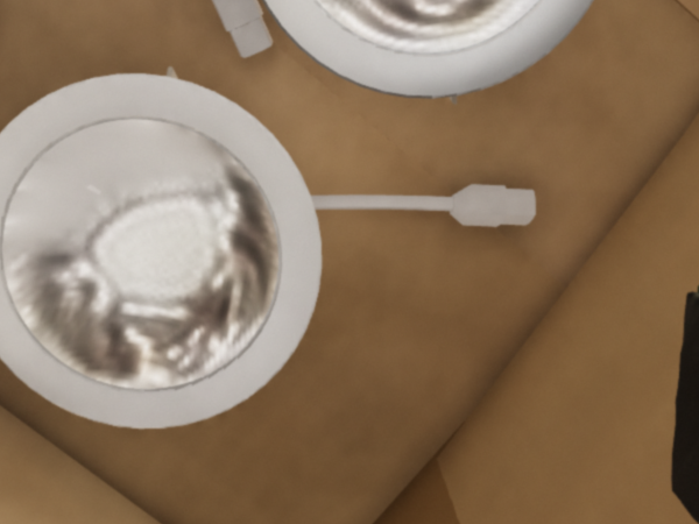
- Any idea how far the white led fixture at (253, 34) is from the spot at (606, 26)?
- About 7.9 cm, straight-line.
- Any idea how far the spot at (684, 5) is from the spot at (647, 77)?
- About 1.7 cm, straight-line.
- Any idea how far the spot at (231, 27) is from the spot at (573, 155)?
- About 8.3 cm, straight-line.
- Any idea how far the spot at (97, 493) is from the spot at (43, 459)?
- About 1.5 cm, straight-line.
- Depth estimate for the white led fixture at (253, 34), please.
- It's 21.5 cm away.
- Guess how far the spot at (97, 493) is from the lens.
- About 23.3 cm from the camera.
